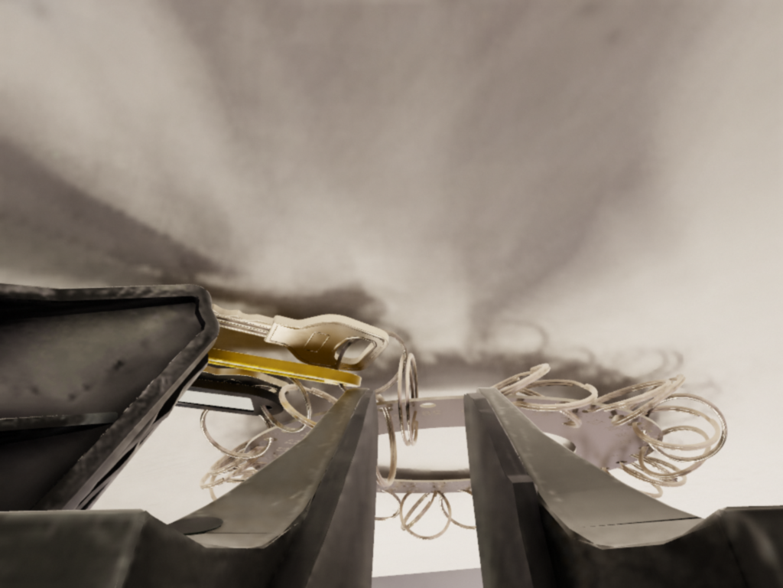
The along-axis distance from the fingertips to the surface at (780,233) works out to 6 mm.
Relative to the jaws, the side-to-side position of the oval ring plate @ (582,426) is 49 mm to the right.
The TCP must translate sideways to align with the surface at (771,305), by 80 mm to the right.
The range from the camera to the oval ring plate @ (582,426) is 183 mm.
To be level with the surface at (598,388), the gripper must still advance 22 mm.
Moving straight along its axis, the tool tip reaches the level of the surface at (771,305) after 12 mm.
